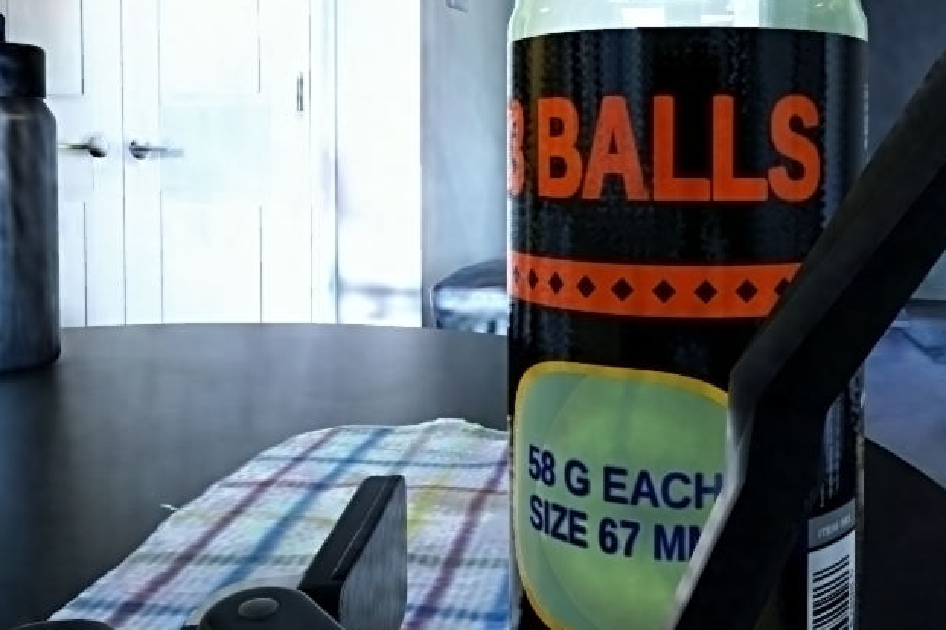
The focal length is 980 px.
- After a 3.4 centimeters push forward along its pointing axis, is the end effector still shy of the point at (783, 102)? Yes or no?
- No
- After a 21 centimeters push forward along its pointing axis, is the end effector still shy of the point at (305, 528)? Yes or no?
- Yes
- After a 2.6 centimeters push forward along its pointing axis, is the end effector still shy of the point at (677, 177)? Yes or no?
- No
- What is the lateral distance, with direction, from the gripper tips to the point at (305, 528), in centimetres? Tell me briefly.
- Roughly 15.1 centimeters to the left.
- How far should you strafe to line up with the point at (783, 102), in centimetres? Tell me briefly.
- 1.8 centimeters to the right, approximately.
